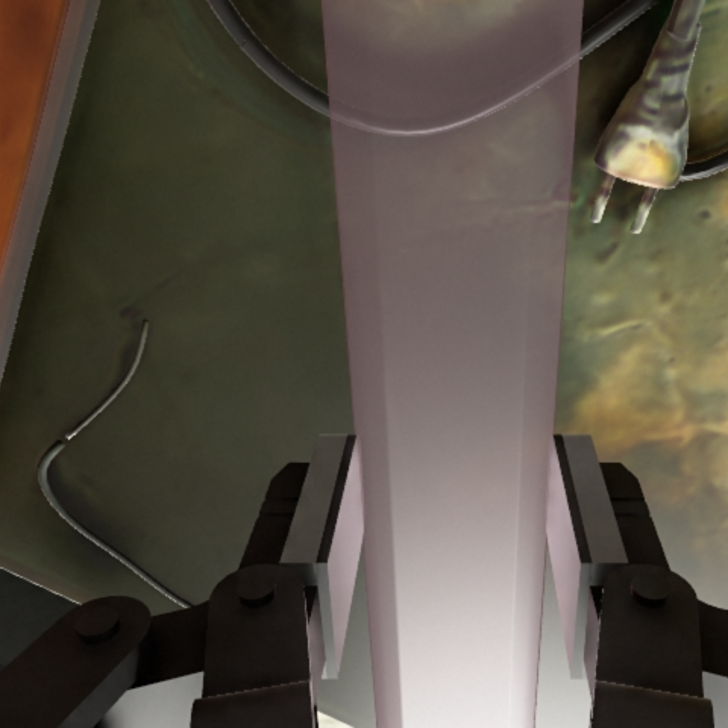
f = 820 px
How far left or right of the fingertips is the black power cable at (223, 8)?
6.5cm to the left, more or less.
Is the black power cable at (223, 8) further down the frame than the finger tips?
No.
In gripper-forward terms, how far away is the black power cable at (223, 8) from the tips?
Approximately 12.9cm.
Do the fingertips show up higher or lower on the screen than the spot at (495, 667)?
In the frame, the fingertips appear higher than the spot at (495, 667).
